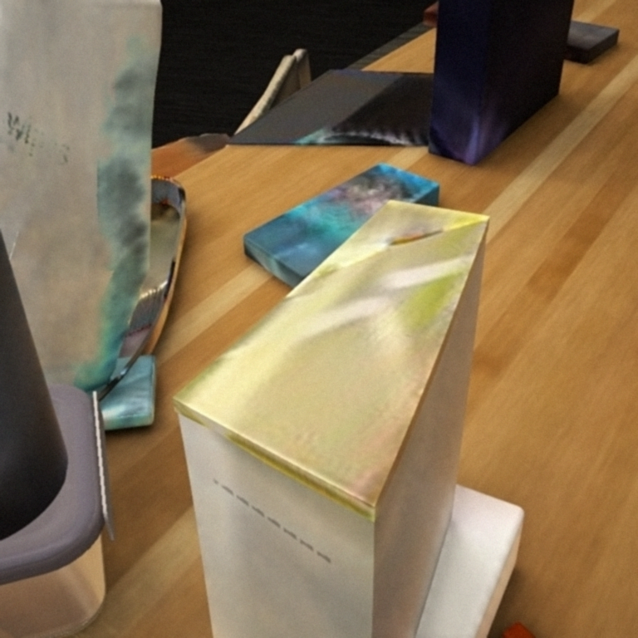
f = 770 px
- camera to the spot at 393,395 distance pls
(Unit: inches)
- 8.5 inches or so.
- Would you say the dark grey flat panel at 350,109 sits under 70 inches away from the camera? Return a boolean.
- true
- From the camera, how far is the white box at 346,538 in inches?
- Its depth is about 7.9 inches.
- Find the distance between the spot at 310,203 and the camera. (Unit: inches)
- Approximately 27.7 inches.
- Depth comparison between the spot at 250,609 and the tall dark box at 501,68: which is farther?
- The tall dark box at 501,68 is deeper.
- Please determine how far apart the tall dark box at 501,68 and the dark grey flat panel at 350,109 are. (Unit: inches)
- The distance is about 8.4 inches.
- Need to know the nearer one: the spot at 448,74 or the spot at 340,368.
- Looks like the spot at 340,368.
